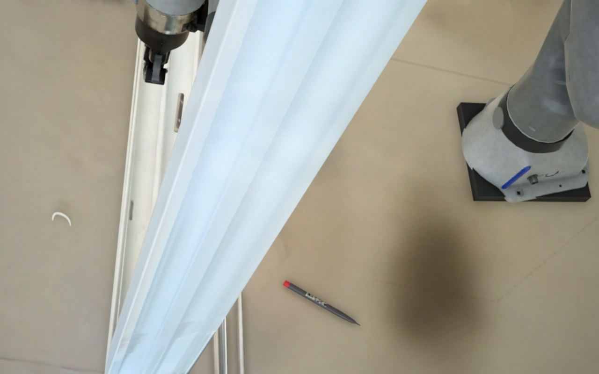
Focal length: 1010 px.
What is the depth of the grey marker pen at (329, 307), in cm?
148.6
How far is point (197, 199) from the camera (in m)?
0.77
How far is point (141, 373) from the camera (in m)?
1.25
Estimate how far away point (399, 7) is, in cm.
53.8
